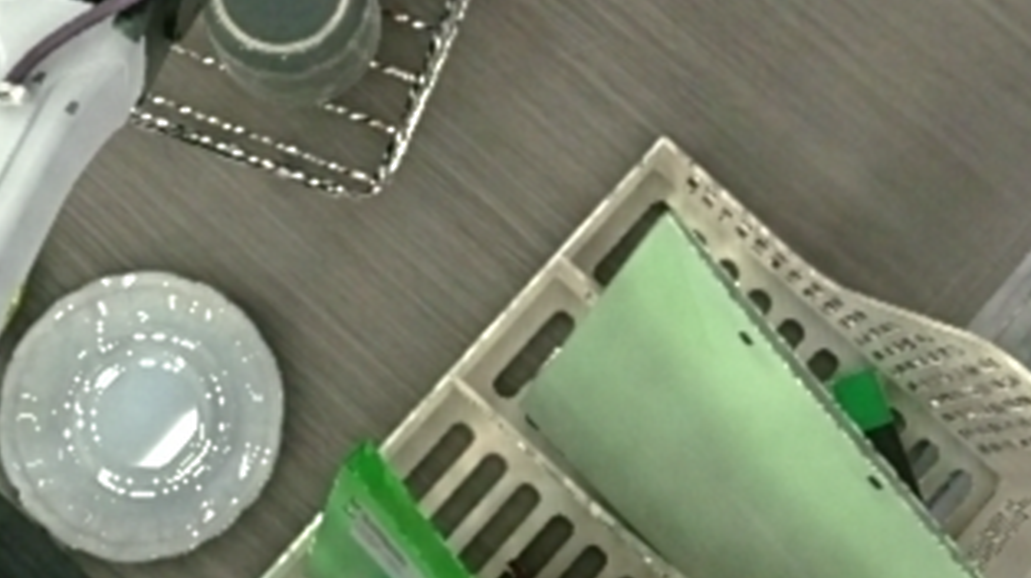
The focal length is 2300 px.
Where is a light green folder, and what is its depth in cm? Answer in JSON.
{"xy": [812, 494], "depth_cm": 101.1}
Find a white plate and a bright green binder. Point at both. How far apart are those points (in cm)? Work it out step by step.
White plate: pixel (155, 428), depth ~ 122.9 cm
Bright green binder: pixel (352, 569), depth ~ 106.9 cm
Offset across the image ~ 12.7 cm
Depth offset = 122.9 - 106.9 = 16.0 cm
Distance = sqrt(offset across the image**2 + depth offset**2) = sqrt(12.7**2 + 16.0**2) = 20.4 cm
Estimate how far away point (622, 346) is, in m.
1.086
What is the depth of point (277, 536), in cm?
122.2
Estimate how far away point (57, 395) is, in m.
1.230
